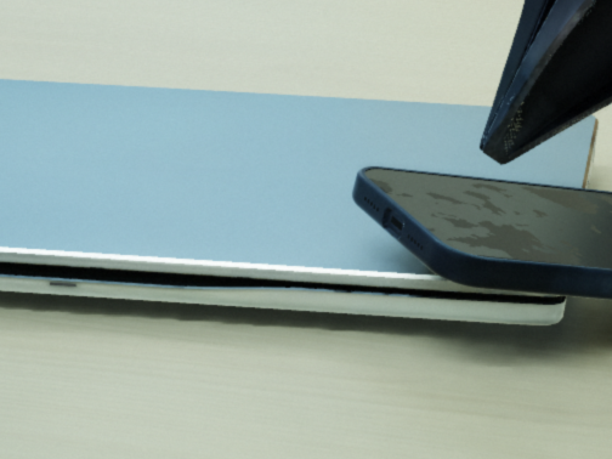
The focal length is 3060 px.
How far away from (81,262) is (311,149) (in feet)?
0.51

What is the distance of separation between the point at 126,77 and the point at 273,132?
0.20 metres

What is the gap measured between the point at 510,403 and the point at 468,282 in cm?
4.1

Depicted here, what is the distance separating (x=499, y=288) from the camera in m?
0.93

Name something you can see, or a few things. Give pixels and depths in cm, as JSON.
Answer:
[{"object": "black rounded slab", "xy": [523, 219], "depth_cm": 98.0}]

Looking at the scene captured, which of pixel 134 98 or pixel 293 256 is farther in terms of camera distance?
pixel 134 98

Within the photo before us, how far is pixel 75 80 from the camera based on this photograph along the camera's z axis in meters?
1.31

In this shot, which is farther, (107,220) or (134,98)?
(134,98)

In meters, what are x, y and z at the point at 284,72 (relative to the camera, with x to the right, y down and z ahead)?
(-0.009, -0.069, 1.334)

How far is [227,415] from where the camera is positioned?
0.90 m

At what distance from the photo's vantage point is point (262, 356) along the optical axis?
951 millimetres

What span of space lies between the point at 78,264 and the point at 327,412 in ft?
0.39

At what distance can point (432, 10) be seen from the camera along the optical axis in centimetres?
147.1

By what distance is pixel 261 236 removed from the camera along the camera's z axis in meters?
1.00

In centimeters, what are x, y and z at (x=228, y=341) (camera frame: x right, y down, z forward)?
(-2.4, 3.5, 96.5)

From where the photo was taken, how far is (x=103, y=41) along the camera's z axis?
4.537 ft

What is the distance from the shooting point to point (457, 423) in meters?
0.90

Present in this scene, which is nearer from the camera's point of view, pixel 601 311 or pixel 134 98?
pixel 601 311
